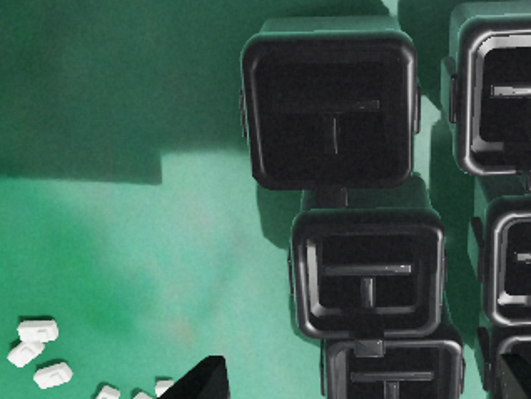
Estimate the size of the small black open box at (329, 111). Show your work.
Real size ≈ 3.7 cm
Edge pixels: (329, 17), (329, 207)
Size in the image = 207 - 17 = 190 px
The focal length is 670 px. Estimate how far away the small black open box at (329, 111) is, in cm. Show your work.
Depth = focal length · real size / size in the image = 670 · 3.7 / 190 = 13.0 cm
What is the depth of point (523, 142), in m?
0.124
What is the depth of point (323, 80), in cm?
12.7
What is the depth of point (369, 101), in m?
0.119
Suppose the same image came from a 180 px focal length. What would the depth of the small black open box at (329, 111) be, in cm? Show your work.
Depth = focal length · real size / size in the image = 180 · 3.7 / 190 = 3.5 cm
